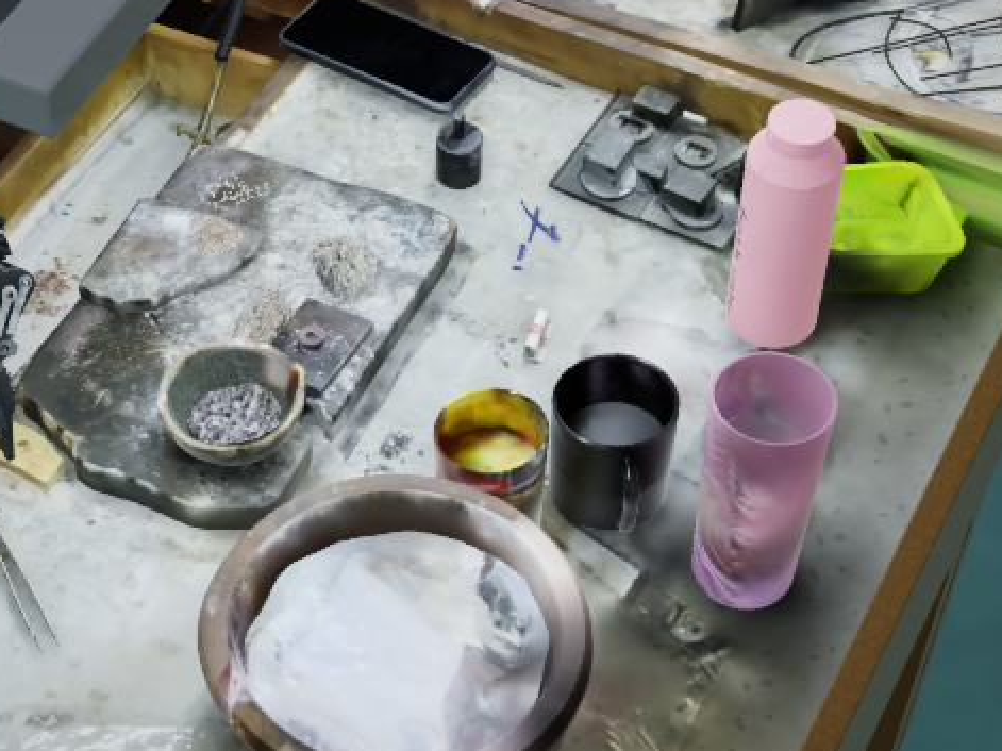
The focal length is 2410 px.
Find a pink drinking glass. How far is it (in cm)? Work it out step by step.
Position in the image: (781, 437)
Edges: (700, 473), (816, 487)
Span in pixels = sqrt((816 - 700)^2 + (487 - 473)^2) = 117 px
Physical span ≈ 7.0 cm
Depth = focal length * physical span / span in pixels = 2410 * 7.0 / 117 = 144.2 cm
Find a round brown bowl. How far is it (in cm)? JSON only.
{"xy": [360, 681], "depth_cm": 143.4}
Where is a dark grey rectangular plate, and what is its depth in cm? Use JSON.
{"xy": [620, 160], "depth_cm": 176.7}
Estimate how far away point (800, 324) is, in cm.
166.8
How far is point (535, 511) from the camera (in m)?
1.540
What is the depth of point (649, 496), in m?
1.573
